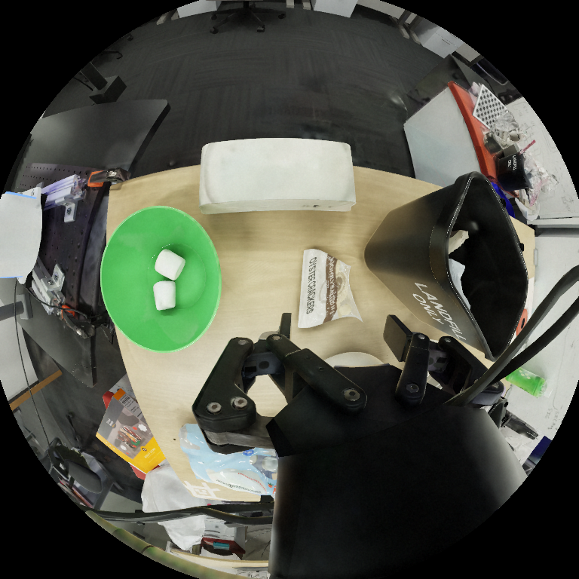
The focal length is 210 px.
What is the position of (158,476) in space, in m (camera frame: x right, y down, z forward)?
(-0.441, 0.632, 0.399)

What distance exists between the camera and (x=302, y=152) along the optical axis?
7.50 inches

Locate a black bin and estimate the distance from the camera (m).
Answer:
(499, 179), 0.466 m

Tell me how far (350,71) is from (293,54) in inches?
16.81

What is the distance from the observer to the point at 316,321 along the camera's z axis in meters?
0.26

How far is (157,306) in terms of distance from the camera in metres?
0.22

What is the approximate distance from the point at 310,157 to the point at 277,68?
1.44 meters

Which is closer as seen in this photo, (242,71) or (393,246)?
(393,246)

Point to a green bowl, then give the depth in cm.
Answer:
[149, 331], 21.2 cm

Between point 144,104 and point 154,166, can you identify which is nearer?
point 144,104

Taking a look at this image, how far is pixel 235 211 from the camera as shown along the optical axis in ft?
0.79

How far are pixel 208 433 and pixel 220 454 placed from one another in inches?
10.55

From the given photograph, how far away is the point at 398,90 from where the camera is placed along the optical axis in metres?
0.91

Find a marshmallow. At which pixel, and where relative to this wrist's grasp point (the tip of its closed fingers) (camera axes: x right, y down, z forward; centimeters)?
(170, 266), offset (-18.1, -5.3, 5.2)

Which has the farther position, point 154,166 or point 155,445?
point 154,166

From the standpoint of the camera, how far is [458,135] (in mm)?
566

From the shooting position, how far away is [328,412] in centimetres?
6.4

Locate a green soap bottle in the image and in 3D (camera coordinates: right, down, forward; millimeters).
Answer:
(509, 378), at (752, 303, 378)

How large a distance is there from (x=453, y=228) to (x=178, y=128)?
133.8 cm

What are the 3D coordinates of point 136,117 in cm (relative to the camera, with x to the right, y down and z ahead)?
(-28.9, -32.6, 22.1)

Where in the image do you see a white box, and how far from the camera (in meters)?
(277,160), 0.189 meters

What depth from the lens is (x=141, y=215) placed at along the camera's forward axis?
176 mm
